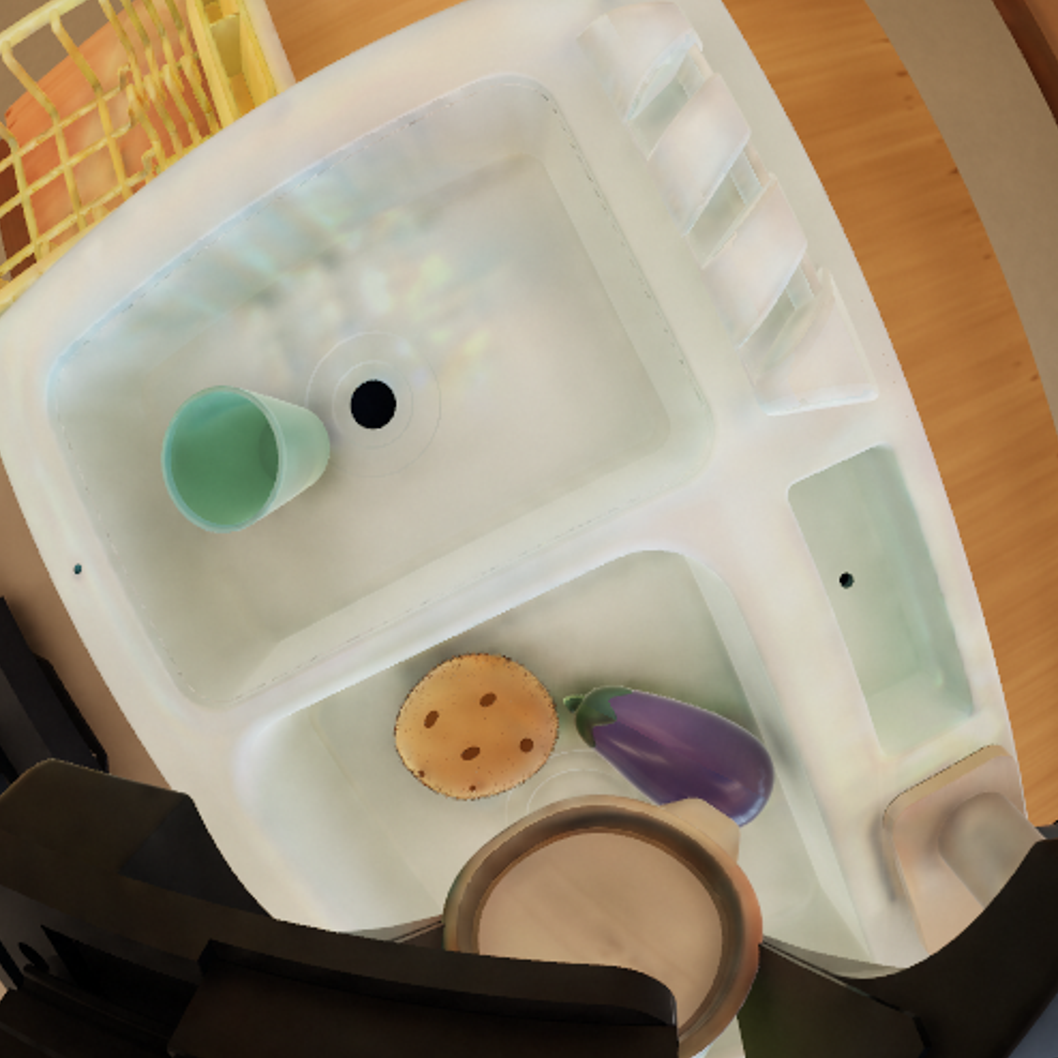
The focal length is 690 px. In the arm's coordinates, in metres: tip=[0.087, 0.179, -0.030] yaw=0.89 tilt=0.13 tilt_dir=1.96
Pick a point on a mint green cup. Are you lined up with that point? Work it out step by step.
Mint green cup: at (228, 437)
Spot straight below the gripper: (590, 874)
Offset right in the picture ≈ -0.122 m
Offset up in the picture ≈ 0.105 m
Picture right, in the arm's axes = (cos(yaw), sin(yaw)) = (cos(0.89), sin(0.89)) = (0.629, 0.777)
Picture up, in the arm's axes = (-sin(yaw), cos(yaw)) = (-0.777, 0.629)
Move = offset right * picture right + offset up * picture up = -0.122 * (0.629, 0.777) + 0.105 * (-0.777, 0.629) = (-0.158, -0.029) m
Target = tip + move = (0.087, 0.179) + (-0.158, -0.029) = (-0.071, 0.150) m
Length of the move = sqrt((-0.158)^2 + (-0.029)^2) = 0.161 m
Lined up (within 0.02 m)? 0.161 >= 0.02, so no
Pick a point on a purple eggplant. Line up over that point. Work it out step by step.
Purple eggplant: at (679, 767)
Spot straight below the gripper: (590, 874)
Offset right in the picture ≈ 0.030 m
Offset up in the picture ≈ 0.005 m
Picture right, in the arm's axes = (cos(yaw), sin(yaw)) = (cos(0.89), sin(0.89)) = (0.629, 0.777)
Picture up, in the arm's axes = (-sin(yaw), cos(yaw)) = (-0.777, 0.629)
Move = offset right * picture right + offset up * picture up = 0.030 * (0.629, 0.777) + 0.005 * (-0.777, 0.629) = (0.015, 0.026) m
Target = tip + move = (0.087, 0.179) + (0.015, 0.026) = (0.102, 0.205) m
Length of the move = sqrt(0.015^2 + 0.026^2) = 0.030 m
Lined up to begin with (within 0.02 m)? 0.030 >= 0.02, so no
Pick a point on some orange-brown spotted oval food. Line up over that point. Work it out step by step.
Orange-brown spotted oval food: at (508, 731)
Spot straight below the gripper: (590, 874)
Offset right in the picture ≈ -0.026 m
Offset up in the picture ≈ 0.015 m
Picture right, in the arm's axes = (cos(yaw), sin(yaw)) = (cos(0.89), sin(0.89)) = (0.629, 0.777)
Picture up, in the arm's axes = (-sin(yaw), cos(yaw)) = (-0.777, 0.629)
Move = offset right * picture right + offset up * picture up = -0.026 * (0.629, 0.777) + 0.015 * (-0.777, 0.629) = (-0.028, -0.011) m
Target = tip + move = (0.087, 0.179) + (-0.028, -0.011) = (0.059, 0.168) m
Length of the move = sqrt((-0.028)^2 + (-0.011)^2) = 0.030 m
Lined up to begin with (within 0.02 m)? 0.030 >= 0.02, so no
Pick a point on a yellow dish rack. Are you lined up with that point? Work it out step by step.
Yellow dish rack: at (215, 11)
Spot straight below the gripper: (590, 874)
Offset right in the picture ≈ -0.183 m
Offset up in the picture ≈ 0.298 m
Picture right, in the arm's axes = (cos(yaw), sin(yaw)) = (cos(0.89), sin(0.89)) = (0.629, 0.777)
Picture up, in the arm's axes = (-sin(yaw), cos(yaw)) = (-0.777, 0.629)
Move = offset right * picture right + offset up * picture up = -0.183 * (0.629, 0.777) + 0.298 * (-0.777, 0.629) = (-0.347, 0.045) m
Target = tip + move = (0.087, 0.179) + (-0.347, 0.045) = (-0.260, 0.224) m
Length of the move = sqrt((-0.347)^2 + 0.045^2) = 0.350 m
Lined up (within 0.02 m)? 0.350 >= 0.02, so no
